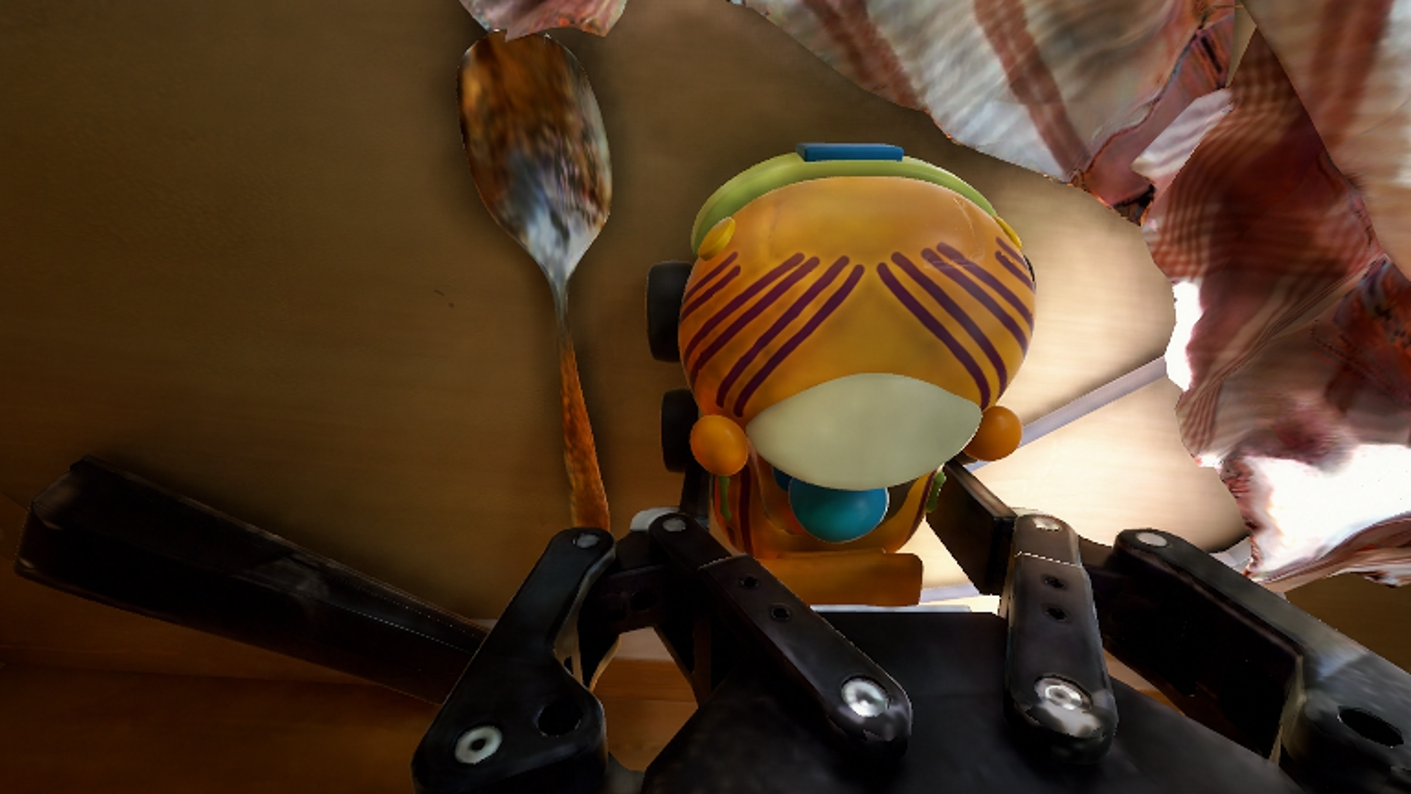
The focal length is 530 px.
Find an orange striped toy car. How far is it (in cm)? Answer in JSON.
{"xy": [785, 322], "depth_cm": 11.0}
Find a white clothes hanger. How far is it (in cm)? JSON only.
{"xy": [1138, 375], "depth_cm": 19.6}
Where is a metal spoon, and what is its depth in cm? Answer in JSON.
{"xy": [522, 113], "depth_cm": 14.7}
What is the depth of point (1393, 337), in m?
0.170
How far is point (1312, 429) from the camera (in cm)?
18.8
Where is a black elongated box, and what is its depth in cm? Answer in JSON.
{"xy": [293, 605], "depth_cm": 23.4}
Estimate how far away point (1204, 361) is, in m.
0.174
